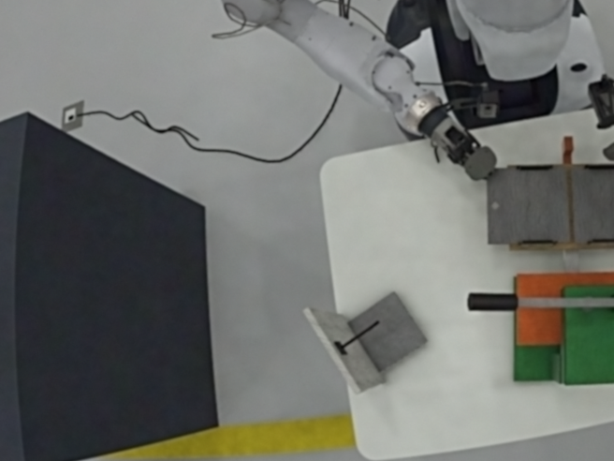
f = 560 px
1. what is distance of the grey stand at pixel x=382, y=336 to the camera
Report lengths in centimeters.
Roughly 98.8cm.
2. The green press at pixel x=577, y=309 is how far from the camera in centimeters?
Approximately 73.9cm.
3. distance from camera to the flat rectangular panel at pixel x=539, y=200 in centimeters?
It's 88.6cm away.
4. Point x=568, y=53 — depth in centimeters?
129.4cm, roughly.
